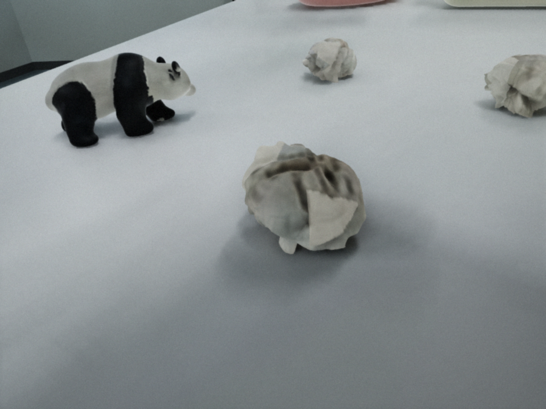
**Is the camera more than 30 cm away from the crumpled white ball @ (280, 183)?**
no

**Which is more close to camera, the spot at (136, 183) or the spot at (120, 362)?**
the spot at (120, 362)

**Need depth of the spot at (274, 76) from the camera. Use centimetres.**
35.3 cm

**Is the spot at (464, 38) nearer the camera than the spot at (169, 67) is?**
no

